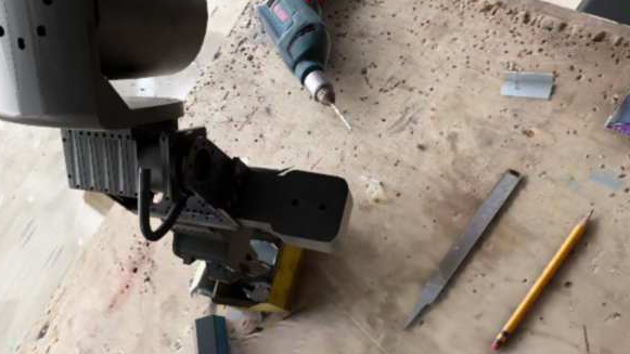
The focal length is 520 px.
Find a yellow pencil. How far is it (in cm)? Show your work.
Location: (580, 230)
Opposite edges: (493, 349), (593, 209)
Size in pixels = sqrt((593 - 493)^2 + (349 - 209)^2) = 172 px
True size: about 15.7 cm
Depth = focal length * true size / size in pixels = 520 * 15.7 / 172 = 47.5 cm
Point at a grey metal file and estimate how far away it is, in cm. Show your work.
Location: (455, 251)
Opposite edges: (403, 330), (515, 171)
Size in pixels = sqrt((515 - 403)^2 + (330 - 171)^2) = 194 px
True size: about 19.2 cm
Depth = focal length * true size / size in pixels = 520 * 19.2 / 194 = 51.5 cm
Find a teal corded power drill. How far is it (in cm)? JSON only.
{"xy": [294, 28], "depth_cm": 61.2}
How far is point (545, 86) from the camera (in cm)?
52.0
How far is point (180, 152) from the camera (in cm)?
31.0
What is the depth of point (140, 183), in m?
0.308
